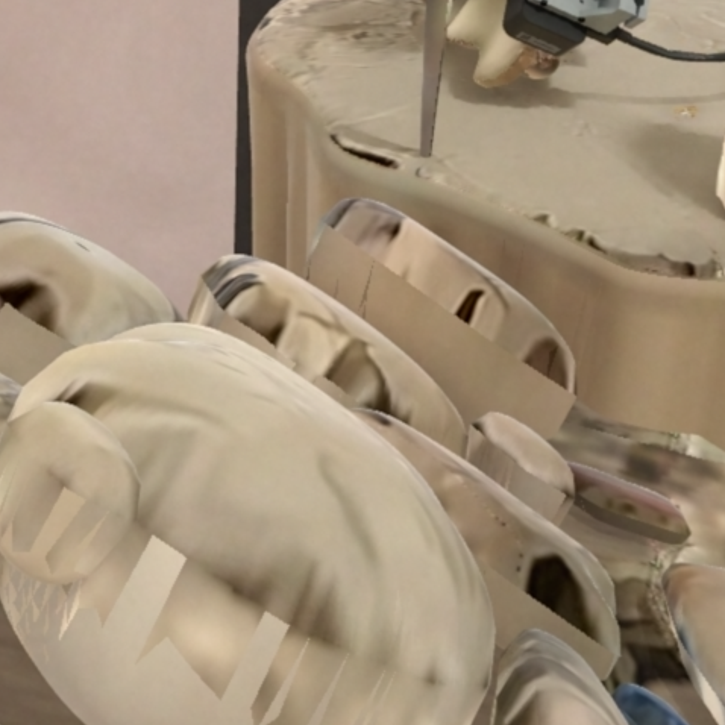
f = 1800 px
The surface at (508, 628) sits 68.0cm from the camera.
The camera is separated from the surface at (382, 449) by 64.1cm.
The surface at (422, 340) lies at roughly 84.1cm from the camera.
